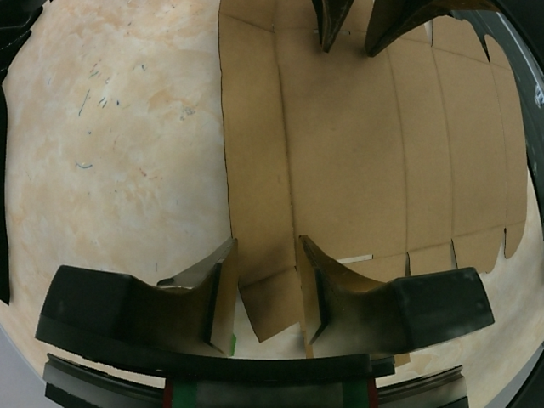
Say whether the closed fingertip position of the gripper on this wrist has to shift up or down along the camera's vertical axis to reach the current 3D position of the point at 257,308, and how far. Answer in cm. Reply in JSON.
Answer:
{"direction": "down", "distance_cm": 4.7}

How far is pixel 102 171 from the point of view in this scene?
6.39 inches

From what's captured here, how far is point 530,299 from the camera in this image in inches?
7.78

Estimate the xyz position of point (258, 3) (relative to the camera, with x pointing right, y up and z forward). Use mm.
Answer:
(-9, 142, 136)

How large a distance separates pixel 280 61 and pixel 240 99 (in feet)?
0.17

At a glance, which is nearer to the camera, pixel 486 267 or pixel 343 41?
pixel 343 41

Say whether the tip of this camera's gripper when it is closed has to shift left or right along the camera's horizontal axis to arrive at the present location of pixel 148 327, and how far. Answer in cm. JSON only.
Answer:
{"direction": "left", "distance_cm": 2.2}

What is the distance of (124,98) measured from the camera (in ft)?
0.51

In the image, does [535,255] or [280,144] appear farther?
[535,255]

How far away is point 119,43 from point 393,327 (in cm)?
24.5

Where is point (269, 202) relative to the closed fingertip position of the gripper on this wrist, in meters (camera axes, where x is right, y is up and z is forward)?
(0.001, 0.019, 0.011)

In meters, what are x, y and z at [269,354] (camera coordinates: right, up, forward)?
(-0.002, -0.128, 0.184)

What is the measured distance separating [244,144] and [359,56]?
0.11 m

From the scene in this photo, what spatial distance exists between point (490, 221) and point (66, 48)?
0.45m

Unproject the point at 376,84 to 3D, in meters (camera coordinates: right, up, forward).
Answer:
(0.078, 0.090, 0.160)

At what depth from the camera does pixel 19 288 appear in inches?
6.76

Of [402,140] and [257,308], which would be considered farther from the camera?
[402,140]

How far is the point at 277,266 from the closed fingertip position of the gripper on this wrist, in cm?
3.0

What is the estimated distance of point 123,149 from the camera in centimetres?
16.1

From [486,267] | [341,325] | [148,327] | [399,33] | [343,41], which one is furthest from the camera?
[486,267]

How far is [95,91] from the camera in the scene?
6.07 inches

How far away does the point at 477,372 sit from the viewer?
0.677 feet

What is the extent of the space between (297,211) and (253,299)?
6.6cm

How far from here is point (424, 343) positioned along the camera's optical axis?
0.092 ft

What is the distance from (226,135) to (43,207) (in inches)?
7.78

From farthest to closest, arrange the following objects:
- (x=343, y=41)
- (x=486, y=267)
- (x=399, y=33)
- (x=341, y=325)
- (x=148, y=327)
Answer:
1. (x=486, y=267)
2. (x=343, y=41)
3. (x=399, y=33)
4. (x=341, y=325)
5. (x=148, y=327)

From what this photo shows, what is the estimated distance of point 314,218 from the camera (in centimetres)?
17.0
